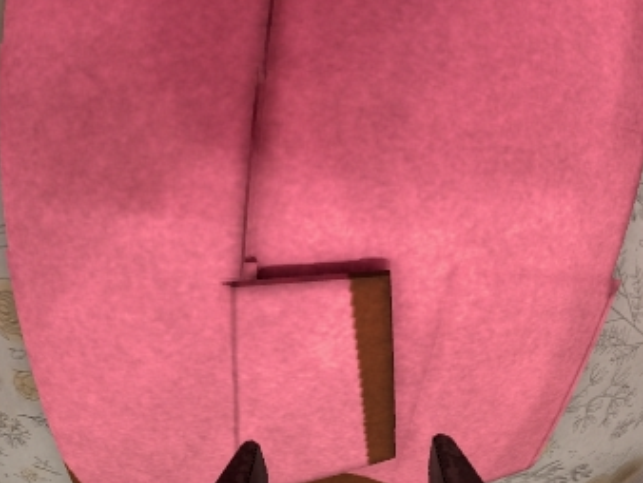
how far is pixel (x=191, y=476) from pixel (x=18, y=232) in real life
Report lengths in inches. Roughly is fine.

5 in

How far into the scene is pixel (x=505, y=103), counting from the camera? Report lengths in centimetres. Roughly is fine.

15 cm

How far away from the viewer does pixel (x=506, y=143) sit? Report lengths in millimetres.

152 mm

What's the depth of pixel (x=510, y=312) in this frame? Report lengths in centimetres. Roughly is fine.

18 cm

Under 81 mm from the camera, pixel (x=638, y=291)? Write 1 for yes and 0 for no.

0

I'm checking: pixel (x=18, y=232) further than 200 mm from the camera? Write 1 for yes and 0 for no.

0

